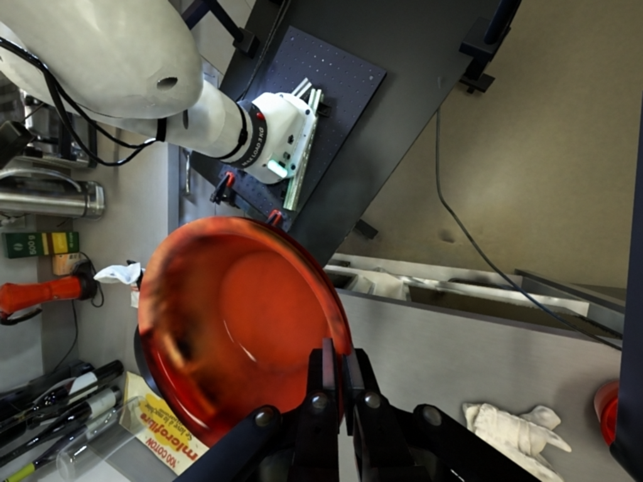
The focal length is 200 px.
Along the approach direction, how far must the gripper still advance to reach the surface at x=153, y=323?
About 33 mm.

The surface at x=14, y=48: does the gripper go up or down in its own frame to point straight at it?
Up.

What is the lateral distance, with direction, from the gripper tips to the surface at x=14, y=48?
269 mm left.

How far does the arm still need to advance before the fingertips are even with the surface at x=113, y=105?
About 111 mm.

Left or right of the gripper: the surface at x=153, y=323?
Left.

